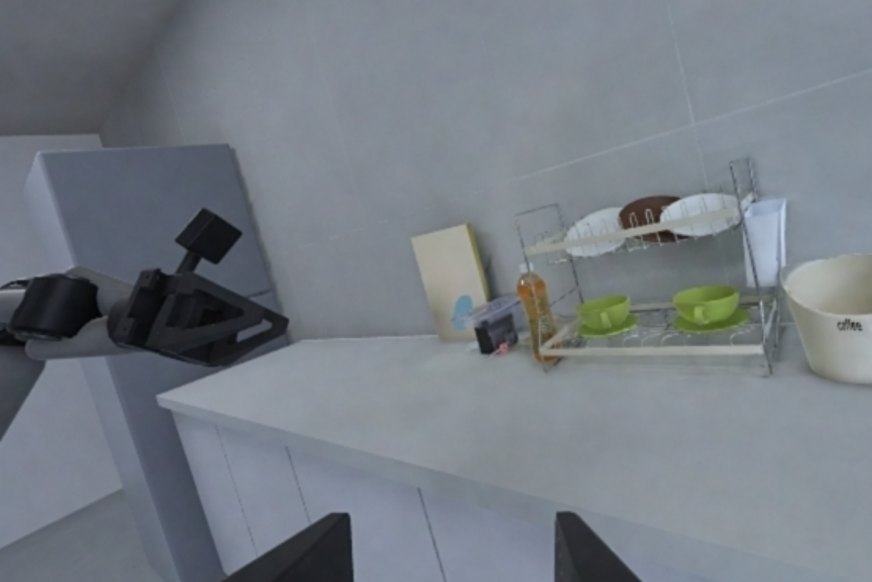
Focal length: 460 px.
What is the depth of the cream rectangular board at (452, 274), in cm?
133.6
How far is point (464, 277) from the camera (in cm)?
129.6
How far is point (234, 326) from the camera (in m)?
0.381
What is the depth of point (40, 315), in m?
0.386
